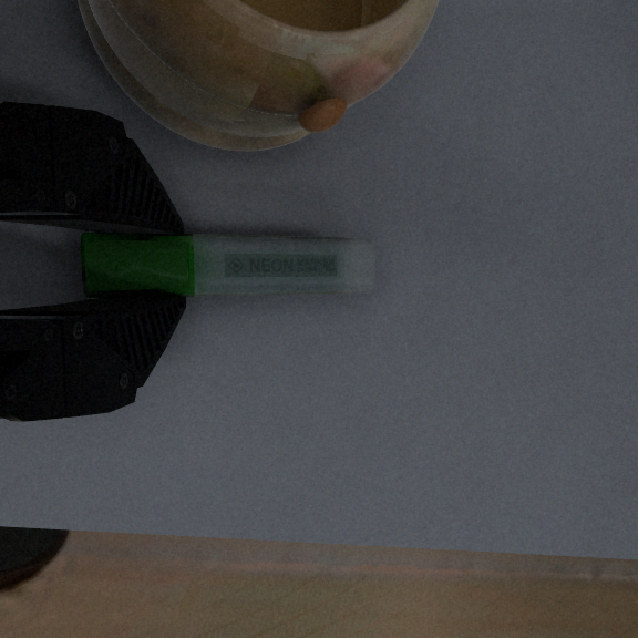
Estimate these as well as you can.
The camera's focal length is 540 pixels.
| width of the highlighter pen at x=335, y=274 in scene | 2 cm |
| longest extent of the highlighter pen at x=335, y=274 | 7 cm |
